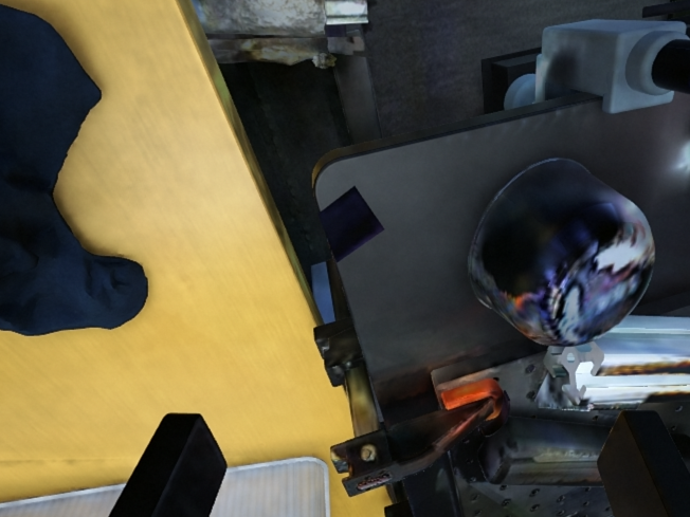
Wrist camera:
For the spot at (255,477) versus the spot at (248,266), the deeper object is the spot at (255,477).
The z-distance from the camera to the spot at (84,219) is 29.2 centimeters.
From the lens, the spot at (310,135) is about 100.3 centimeters away.
